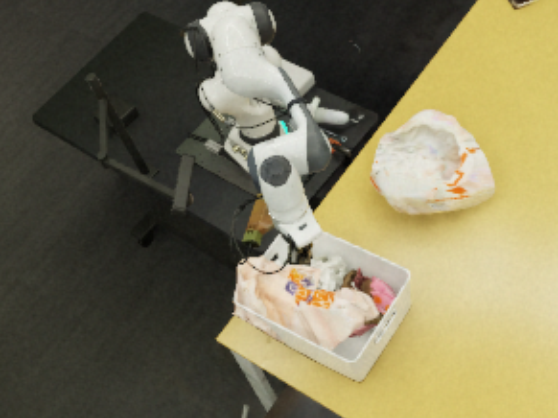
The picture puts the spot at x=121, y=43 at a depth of 10 ft.
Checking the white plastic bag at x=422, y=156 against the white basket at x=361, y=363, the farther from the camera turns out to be the white plastic bag.
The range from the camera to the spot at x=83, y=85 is 10 ft.
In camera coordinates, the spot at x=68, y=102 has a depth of 10 ft.
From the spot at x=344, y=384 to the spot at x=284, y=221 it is 2 ft.
